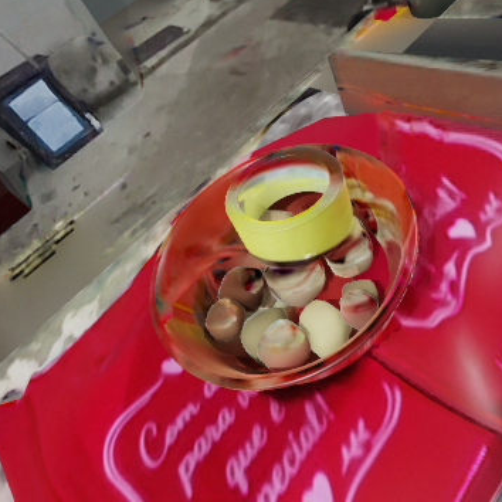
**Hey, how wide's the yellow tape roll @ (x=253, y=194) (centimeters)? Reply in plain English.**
Looks like 9.2 centimetres.

